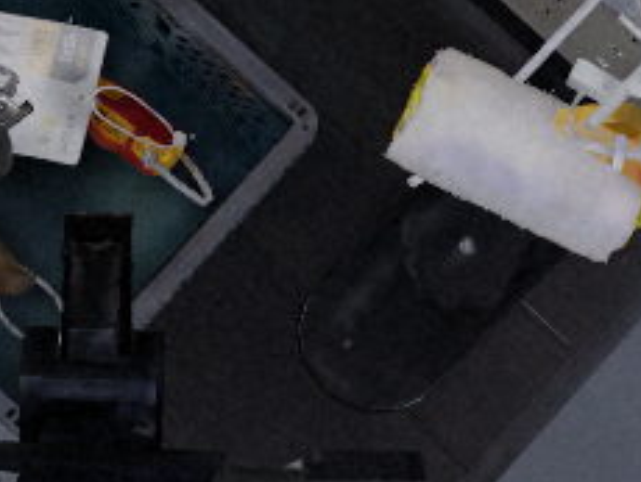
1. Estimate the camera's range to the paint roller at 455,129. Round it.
0.9 m
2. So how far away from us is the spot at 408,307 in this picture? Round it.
1.4 m
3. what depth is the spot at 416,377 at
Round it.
1.4 m
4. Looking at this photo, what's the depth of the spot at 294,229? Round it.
1.4 m
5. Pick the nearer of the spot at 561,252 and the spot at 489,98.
the spot at 489,98
